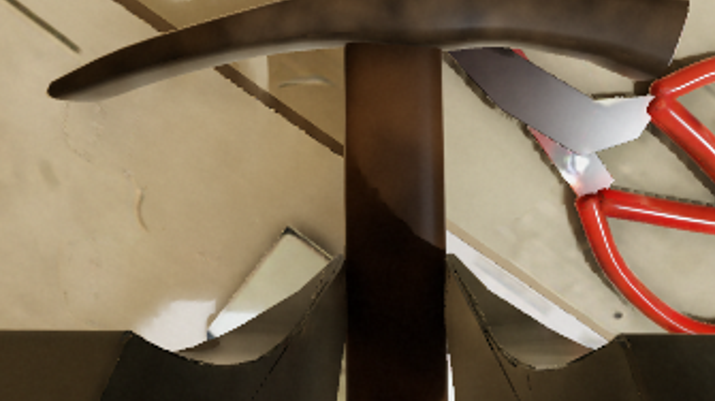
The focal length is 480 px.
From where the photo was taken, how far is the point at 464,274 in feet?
0.396

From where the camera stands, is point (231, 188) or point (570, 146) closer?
point (570, 146)

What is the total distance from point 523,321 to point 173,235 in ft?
0.579

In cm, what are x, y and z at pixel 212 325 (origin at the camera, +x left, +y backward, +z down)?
(6.6, -22.3, 5.8)

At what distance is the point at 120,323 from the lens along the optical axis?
237mm

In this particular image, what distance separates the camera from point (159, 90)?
0.207 meters

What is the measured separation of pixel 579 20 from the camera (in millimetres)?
119

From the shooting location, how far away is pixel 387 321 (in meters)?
0.141

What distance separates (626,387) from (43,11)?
0.243 m

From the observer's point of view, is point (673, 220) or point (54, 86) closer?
point (54, 86)

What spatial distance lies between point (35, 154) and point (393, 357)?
0.604 ft

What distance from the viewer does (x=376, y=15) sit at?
0.122 meters

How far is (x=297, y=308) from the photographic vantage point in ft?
0.330

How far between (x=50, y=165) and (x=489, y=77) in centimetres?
19.2

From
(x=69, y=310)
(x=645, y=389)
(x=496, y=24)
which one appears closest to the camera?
(x=645, y=389)

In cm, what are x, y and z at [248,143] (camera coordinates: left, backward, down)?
(4.6, -20.8, -2.4)

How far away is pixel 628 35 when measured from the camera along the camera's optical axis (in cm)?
11.8
